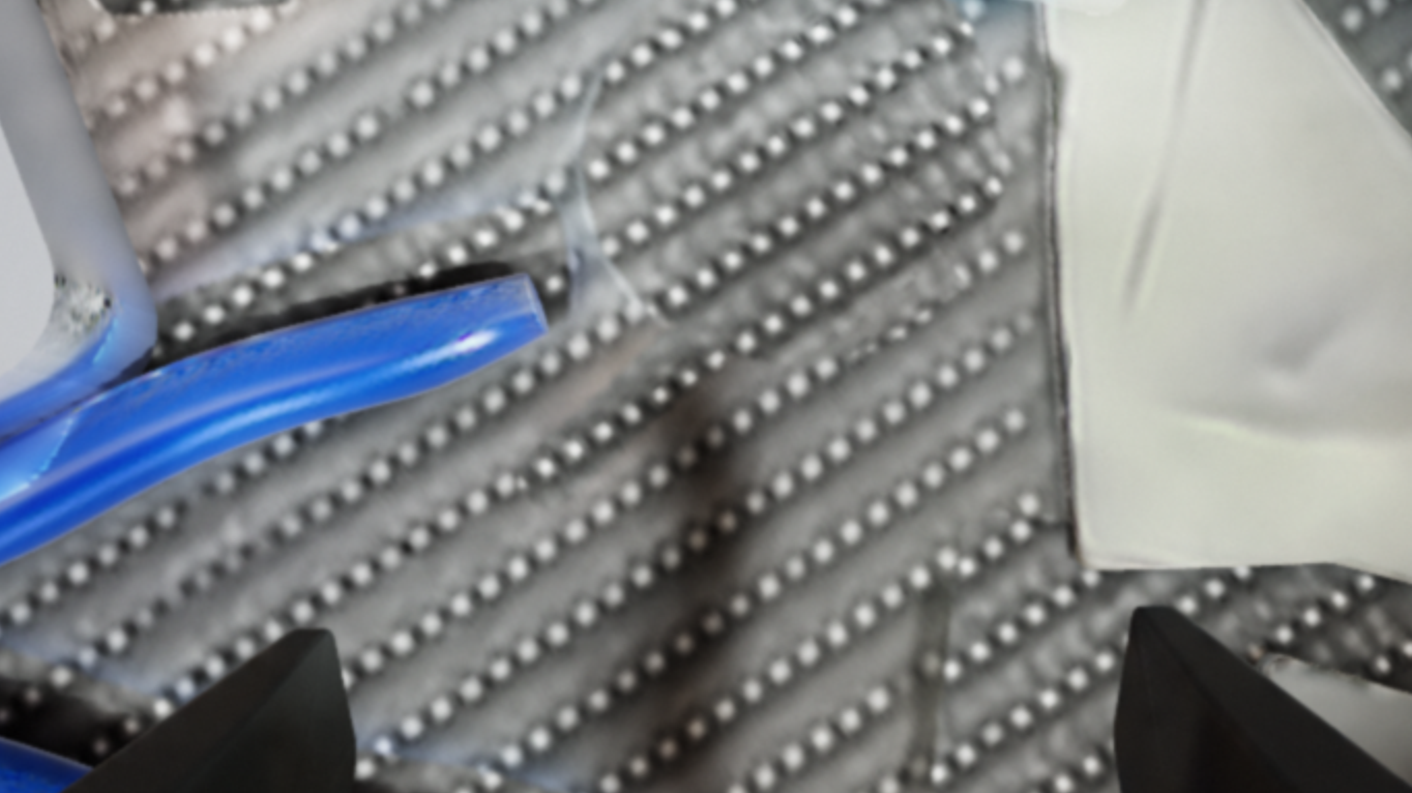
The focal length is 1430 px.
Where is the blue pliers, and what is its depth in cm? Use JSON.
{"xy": [183, 429], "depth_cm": 16.3}
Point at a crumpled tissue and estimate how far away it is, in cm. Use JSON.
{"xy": [1361, 330], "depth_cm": 17.6}
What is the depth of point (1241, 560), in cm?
17.3
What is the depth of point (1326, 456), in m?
0.173
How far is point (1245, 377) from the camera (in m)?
0.175
